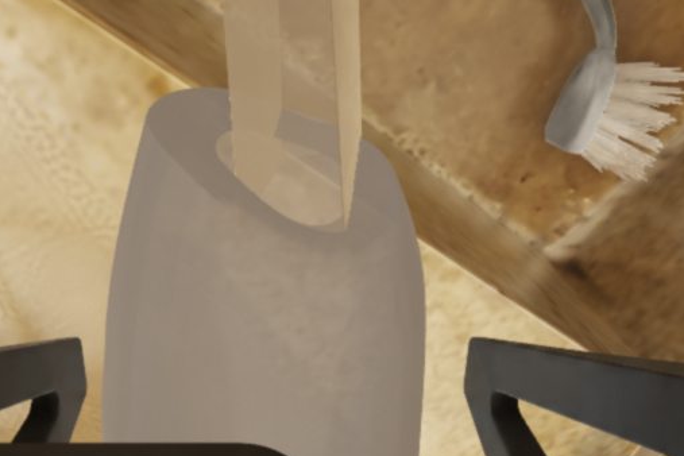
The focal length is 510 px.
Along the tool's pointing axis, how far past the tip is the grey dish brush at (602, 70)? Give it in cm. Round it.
15 centimetres.
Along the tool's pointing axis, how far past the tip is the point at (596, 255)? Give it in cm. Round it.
17 centimetres.
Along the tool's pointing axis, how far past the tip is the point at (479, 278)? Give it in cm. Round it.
6 centimetres.
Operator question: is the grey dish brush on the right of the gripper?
Yep.
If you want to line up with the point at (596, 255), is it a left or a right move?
Right.
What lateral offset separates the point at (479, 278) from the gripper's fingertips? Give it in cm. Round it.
7 centimetres right.
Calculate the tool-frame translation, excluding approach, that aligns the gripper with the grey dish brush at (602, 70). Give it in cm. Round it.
15 centimetres right, 7 centimetres up.
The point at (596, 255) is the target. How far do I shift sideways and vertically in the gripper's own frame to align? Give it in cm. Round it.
18 centimetres right, 3 centimetres down.
